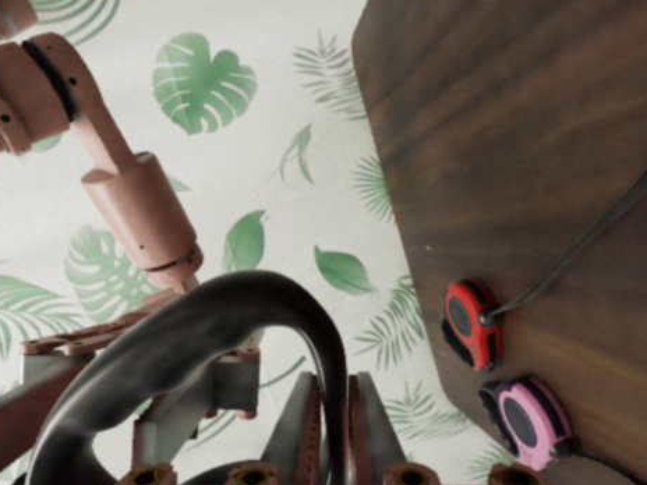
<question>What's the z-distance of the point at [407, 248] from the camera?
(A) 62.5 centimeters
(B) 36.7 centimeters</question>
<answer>A</answer>
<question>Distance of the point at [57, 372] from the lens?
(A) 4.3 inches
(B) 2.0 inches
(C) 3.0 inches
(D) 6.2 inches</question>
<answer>D</answer>
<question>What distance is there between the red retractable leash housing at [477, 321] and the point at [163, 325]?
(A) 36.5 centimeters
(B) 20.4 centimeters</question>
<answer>A</answer>
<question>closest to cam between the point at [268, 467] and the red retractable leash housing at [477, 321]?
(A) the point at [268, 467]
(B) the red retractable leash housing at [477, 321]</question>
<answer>A</answer>
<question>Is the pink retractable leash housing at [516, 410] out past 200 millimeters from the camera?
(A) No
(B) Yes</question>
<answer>B</answer>
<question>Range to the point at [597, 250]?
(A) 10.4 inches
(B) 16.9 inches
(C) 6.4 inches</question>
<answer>A</answer>
